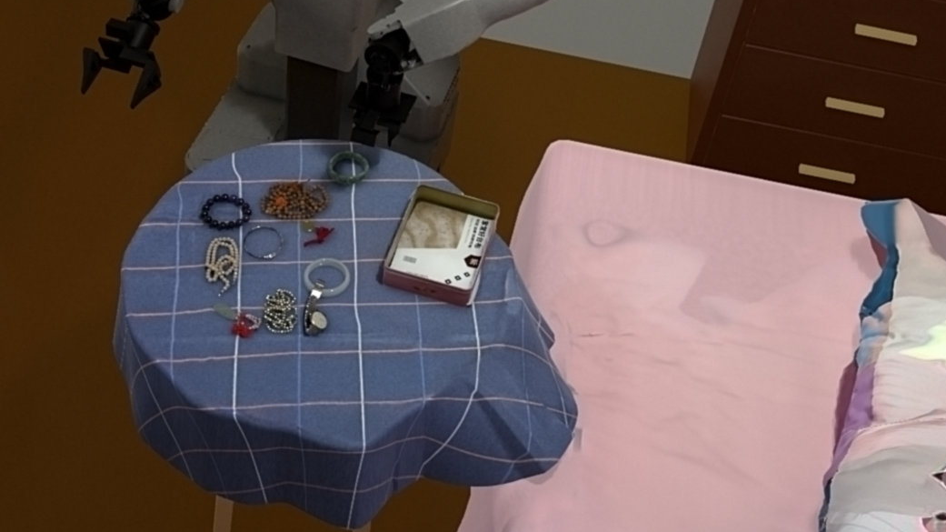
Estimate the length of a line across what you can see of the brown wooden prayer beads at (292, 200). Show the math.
Actual size ~ 11.7 cm
Endpoints: (260, 203), (328, 197)
Size in the image = sqrt((328 - 260)**2 + (203 - 197)**2) = 68 px
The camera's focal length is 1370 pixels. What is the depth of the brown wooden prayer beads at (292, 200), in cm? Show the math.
Distance from the camera = focal length * actual size / size in the image = 1370 * 11.7 / 68 = 235.7 cm
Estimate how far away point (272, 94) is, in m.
3.146
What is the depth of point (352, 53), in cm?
279.0
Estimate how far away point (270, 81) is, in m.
3.121
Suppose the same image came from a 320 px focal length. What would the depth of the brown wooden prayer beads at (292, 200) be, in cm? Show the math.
Distance from the camera = focal length * actual size / size in the image = 320 * 11.7 / 68 = 55.1 cm
